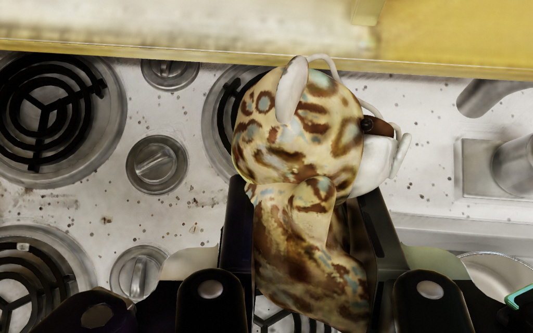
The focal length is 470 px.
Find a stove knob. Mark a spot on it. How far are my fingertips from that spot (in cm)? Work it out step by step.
Where the fingertips would meet: pixel (300, 204), depth ≈ 12.9 cm
Stove knob: pixel (156, 170), depth ≈ 39.3 cm
Forward = object depth - fingertip depth = 39.3 - 12.9 = 26.4 cm
Right of the fingertips ≈ -10.1 cm
Down from the fingertips ≈ -0.7 cm
Total distance = √(forward² + right² + down²) = √(26.4² + (-10.1)² + (-0.7)²) = 28.3 cm
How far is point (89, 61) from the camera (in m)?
0.42
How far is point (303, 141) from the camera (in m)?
0.10
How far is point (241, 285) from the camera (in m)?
0.09
